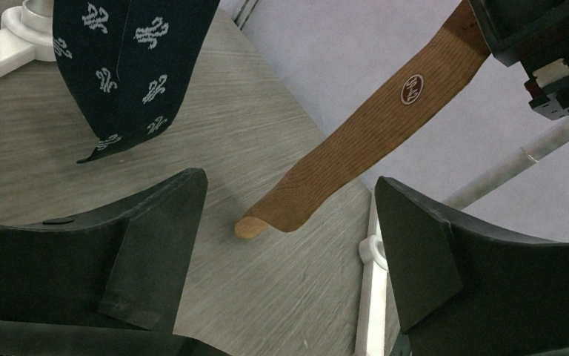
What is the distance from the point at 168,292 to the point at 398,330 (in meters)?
0.426

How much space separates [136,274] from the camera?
90mm

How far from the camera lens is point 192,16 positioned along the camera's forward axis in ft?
0.651

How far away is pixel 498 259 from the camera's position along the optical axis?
6.8 cm

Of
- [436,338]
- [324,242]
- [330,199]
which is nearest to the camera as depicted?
[436,338]

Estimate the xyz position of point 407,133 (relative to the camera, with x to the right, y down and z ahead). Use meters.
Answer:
(0.070, -0.026, 0.176)

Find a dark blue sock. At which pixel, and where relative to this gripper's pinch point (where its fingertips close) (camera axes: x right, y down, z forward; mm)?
(163, 38), offset (-77, -82, 46)

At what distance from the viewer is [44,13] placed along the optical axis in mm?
320

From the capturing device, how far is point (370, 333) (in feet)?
1.226

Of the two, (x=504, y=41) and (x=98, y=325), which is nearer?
(x=98, y=325)

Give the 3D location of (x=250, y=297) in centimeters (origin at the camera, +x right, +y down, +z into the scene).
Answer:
(-3.6, 12.9, 33.2)

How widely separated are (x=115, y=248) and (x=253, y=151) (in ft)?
1.315

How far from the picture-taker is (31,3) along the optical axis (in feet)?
1.025

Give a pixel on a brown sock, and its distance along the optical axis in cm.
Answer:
(453, 55), 17.1 cm

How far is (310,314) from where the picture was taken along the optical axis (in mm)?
366

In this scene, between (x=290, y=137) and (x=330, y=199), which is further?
(x=290, y=137)

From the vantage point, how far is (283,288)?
0.364 m

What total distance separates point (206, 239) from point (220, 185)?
0.082 m

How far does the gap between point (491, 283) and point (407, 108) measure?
0.136 metres
